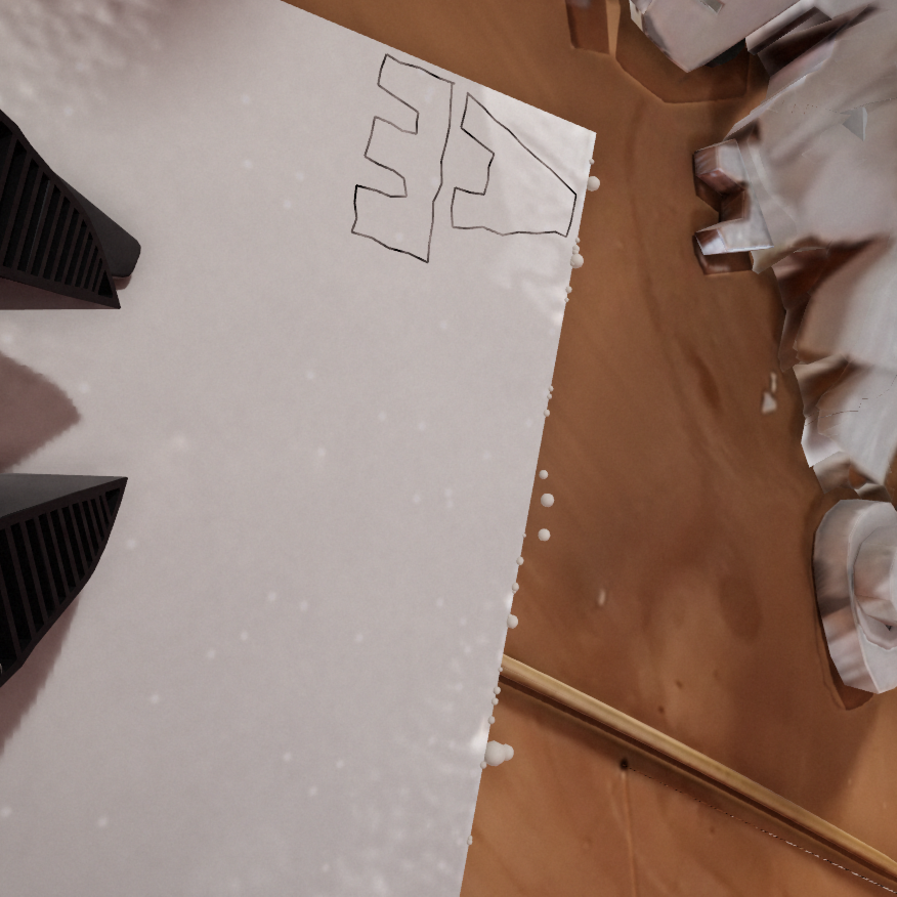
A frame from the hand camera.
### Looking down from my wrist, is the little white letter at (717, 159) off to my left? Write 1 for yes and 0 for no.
0

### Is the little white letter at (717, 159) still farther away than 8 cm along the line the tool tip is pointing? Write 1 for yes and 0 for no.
1

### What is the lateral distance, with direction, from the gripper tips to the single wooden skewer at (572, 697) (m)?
Just about 0.086 m to the right.

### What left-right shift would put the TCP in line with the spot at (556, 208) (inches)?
Close to 3.3 in to the right.

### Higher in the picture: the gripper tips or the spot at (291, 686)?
In the picture, the gripper tips appear higher than the spot at (291, 686).

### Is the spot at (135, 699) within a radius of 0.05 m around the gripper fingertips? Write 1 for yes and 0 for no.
0

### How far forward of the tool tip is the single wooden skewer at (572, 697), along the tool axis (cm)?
13.6 cm or so.

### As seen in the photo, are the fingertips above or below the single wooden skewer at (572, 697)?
The fingertips appear above the single wooden skewer at (572, 697) in the photo.

